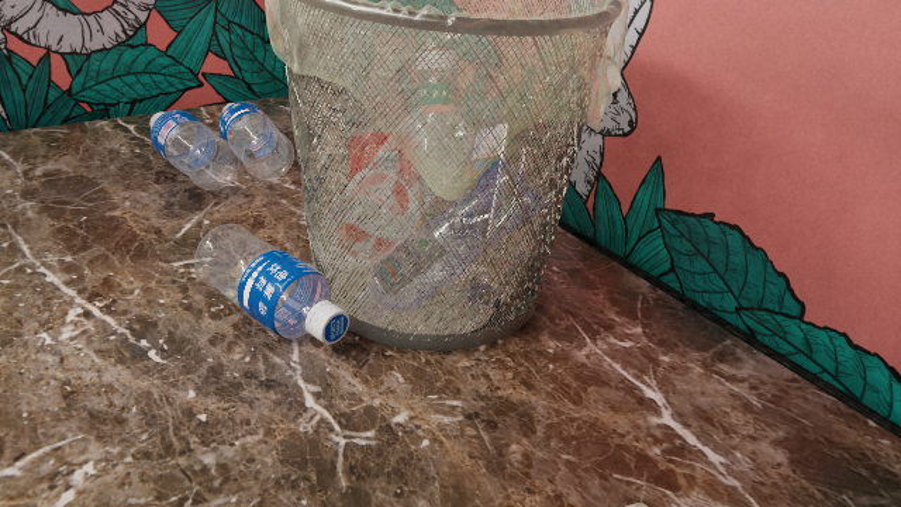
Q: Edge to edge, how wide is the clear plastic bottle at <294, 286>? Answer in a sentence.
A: A gripper closing on the clear plastic bottle at <294, 286> needs an opening of about 6.0cm.
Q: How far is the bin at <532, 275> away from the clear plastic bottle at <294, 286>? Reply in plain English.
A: Straight-line distance, the bin at <532, 275> to the clear plastic bottle at <294, 286>: 20.4cm.
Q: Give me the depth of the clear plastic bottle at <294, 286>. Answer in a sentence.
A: The depth of the clear plastic bottle at <294, 286> is 57.0cm.
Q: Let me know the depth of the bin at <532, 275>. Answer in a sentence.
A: The camera is separated from the bin at <532, 275> by 61.5cm.
